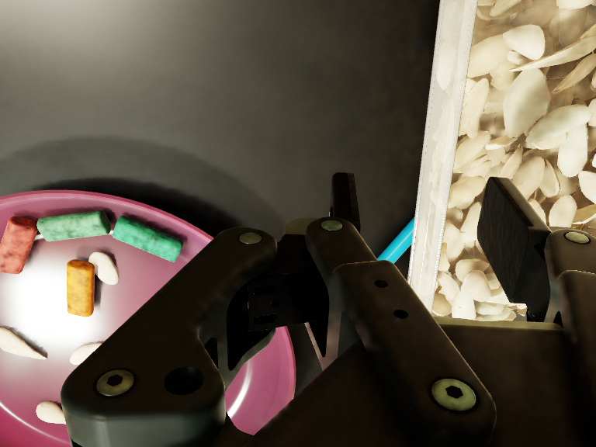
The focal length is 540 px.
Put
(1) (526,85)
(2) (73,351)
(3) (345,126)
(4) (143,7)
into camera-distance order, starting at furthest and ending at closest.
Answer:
(2) (73,351)
(3) (345,126)
(4) (143,7)
(1) (526,85)

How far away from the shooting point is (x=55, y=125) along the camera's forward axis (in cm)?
22.3

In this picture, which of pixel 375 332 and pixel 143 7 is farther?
pixel 143 7

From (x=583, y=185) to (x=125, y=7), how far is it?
0.18 meters

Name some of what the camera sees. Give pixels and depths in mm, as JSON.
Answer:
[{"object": "seed", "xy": [563, 124], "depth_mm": 178}, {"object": "green cylinder", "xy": [60, 223], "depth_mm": 226}]

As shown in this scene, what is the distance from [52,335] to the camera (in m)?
0.26

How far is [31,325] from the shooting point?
26.1 centimetres

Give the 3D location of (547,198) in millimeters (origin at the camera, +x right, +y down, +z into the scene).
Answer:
(99, -10, 214)

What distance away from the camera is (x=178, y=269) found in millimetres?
249

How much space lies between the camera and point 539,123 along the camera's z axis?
7.00 inches

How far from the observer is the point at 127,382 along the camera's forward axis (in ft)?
0.26

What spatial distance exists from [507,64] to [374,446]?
146 mm

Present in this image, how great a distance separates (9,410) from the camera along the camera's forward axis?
284mm

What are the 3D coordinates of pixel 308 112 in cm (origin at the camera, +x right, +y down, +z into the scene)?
(0.4, -4.6, 22.3)

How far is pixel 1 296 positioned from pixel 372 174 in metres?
0.18

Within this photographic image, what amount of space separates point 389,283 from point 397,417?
0.03 m

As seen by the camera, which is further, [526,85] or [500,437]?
[526,85]

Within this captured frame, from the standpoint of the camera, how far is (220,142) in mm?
227
